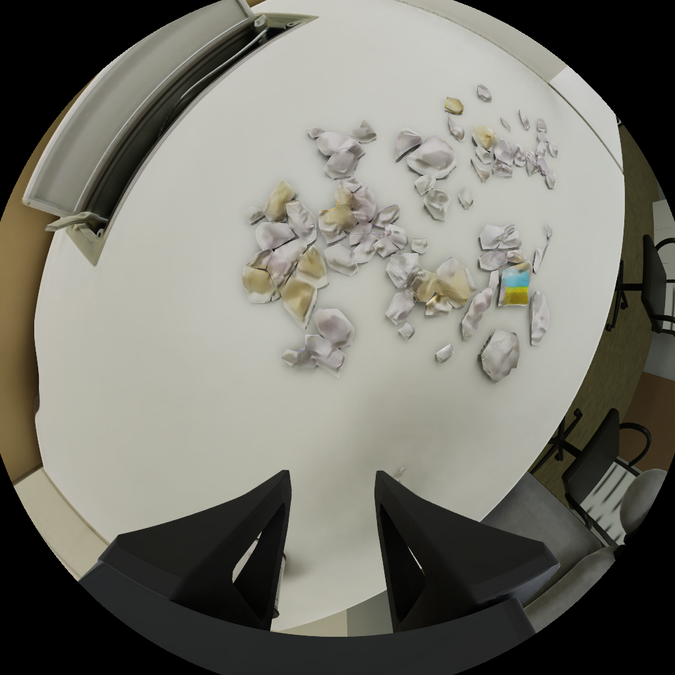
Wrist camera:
1. how far is the yellow faceted flake at (259, 289) from the white paper scrap at (406, 138) in real life
Measure in cm. Digits only.
19.3
2. how far is the spot at (523, 482) from the spot at (495, 289) in real life
Measure in cm. Digits only.
29.1
3. how far is the spot at (485, 255) from the spot at (510, 525) in real life
Measure in cm. Digits only.
35.2
4. how far is the spot at (487, 262) from the spot at (519, 517) in real life
Measure in cm. Digits only.
33.4
5. What's the distance to the spot at (487, 262) from the camera position (cm)? Digits only.
18.8
6. Estimate the distance from the camera to the yellow faceted flake at (259, 289). Measure in cm. Digits only.
19.2
7. I'd like the distance from the camera to the spot at (485, 255). Measure in cm. Digits only.
18.8
